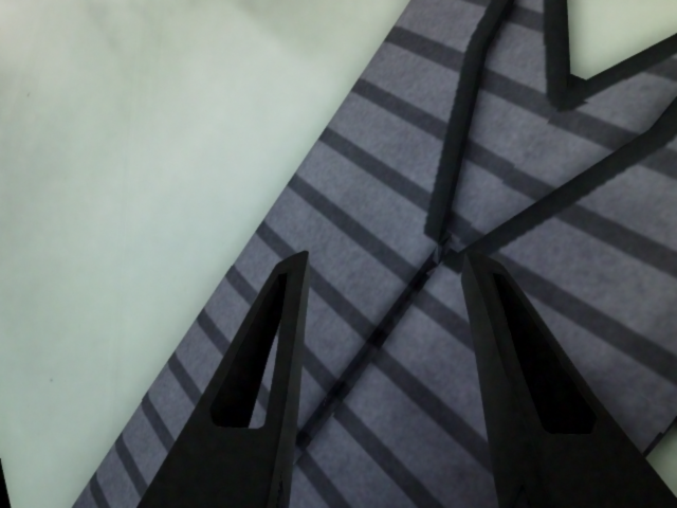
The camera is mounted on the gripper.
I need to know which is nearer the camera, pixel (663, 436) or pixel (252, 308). pixel (252, 308)
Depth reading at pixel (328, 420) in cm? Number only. 19.5
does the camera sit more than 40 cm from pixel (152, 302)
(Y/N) N
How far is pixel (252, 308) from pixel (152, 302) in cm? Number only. 19.7
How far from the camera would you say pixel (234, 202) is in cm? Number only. 26.4
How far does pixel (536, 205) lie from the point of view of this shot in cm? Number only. 17.1
